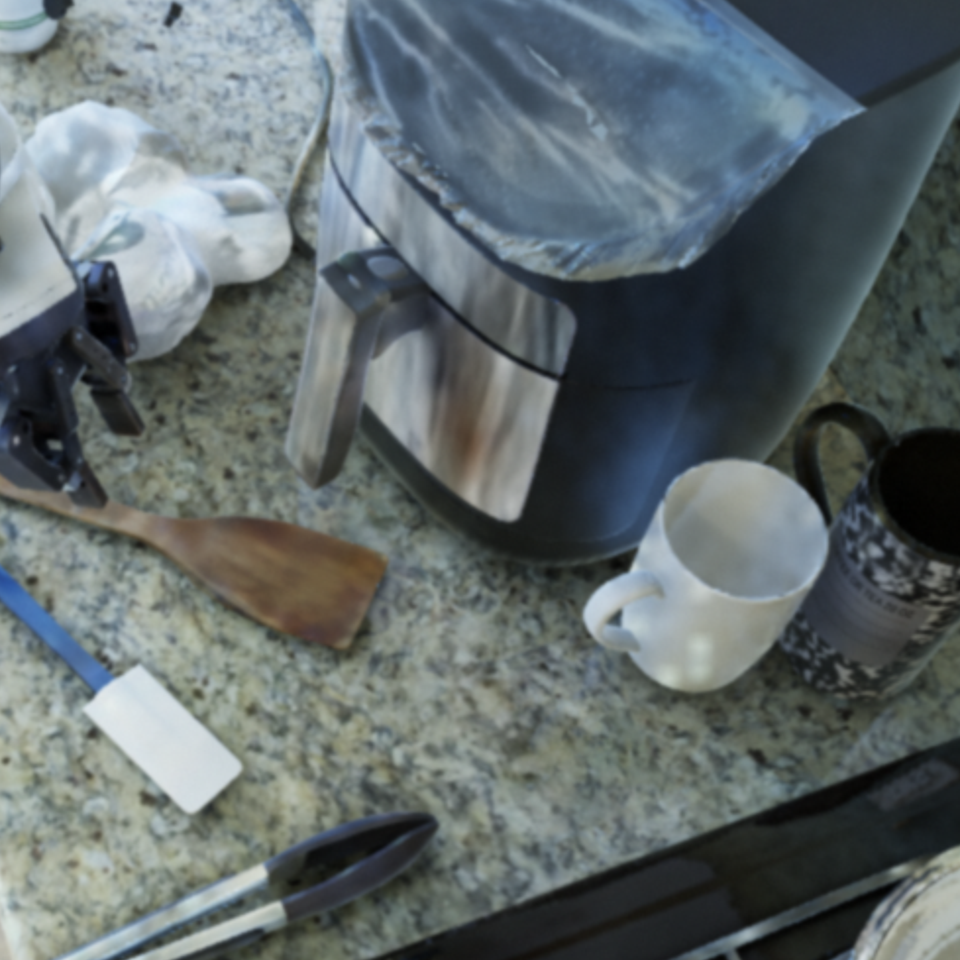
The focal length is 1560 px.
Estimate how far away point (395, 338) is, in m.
0.814
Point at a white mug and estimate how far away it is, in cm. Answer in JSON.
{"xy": [713, 523], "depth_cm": 89.2}
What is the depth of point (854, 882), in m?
0.836
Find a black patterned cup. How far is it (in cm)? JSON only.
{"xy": [872, 639], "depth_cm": 84.4}
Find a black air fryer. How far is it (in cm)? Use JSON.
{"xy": [737, 59], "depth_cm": 66.4}
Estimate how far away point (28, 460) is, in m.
0.821
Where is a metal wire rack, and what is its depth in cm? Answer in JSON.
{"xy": [851, 890], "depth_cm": 81.5}
